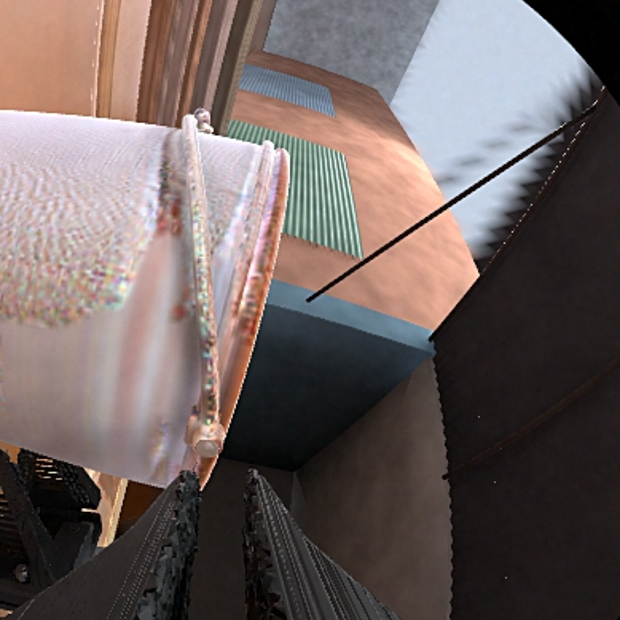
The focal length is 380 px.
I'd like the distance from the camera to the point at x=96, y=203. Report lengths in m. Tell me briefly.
Somewhere near 0.099 meters.

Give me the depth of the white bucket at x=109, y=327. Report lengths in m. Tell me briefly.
Estimated at 0.097 meters.

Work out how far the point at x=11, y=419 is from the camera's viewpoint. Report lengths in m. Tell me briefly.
Somewhere near 0.101 meters.

